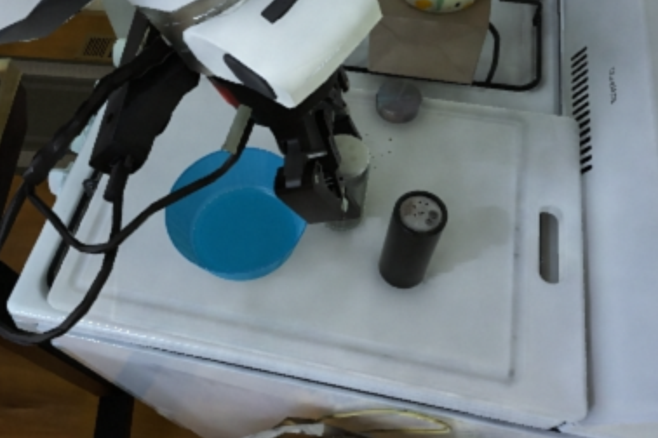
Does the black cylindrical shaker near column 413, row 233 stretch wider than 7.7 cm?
no
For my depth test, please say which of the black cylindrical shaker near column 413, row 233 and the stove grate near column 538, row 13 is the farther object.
stove grate
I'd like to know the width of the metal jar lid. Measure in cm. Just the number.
4.4
